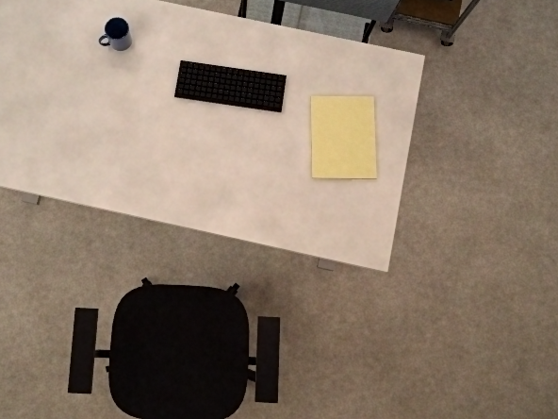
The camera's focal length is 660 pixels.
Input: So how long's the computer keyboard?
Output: 0.36m
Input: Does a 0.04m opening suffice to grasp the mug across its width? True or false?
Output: false
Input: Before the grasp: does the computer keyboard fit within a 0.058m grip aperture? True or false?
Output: false
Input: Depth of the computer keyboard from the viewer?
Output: 2.18m
